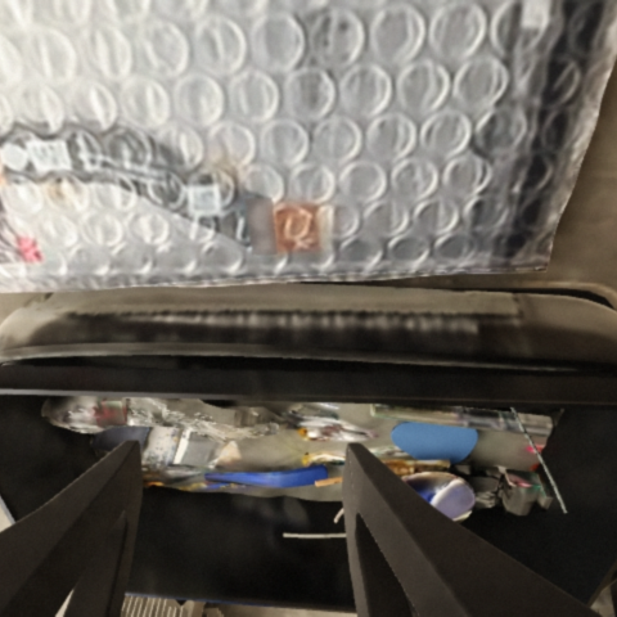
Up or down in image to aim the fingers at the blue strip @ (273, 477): down
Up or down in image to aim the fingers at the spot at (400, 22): up
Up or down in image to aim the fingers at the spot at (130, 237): up
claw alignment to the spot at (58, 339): left by 5.3 centimeters and up by 0.9 centimeters
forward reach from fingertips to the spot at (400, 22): 2.8 centimeters
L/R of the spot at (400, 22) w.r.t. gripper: right
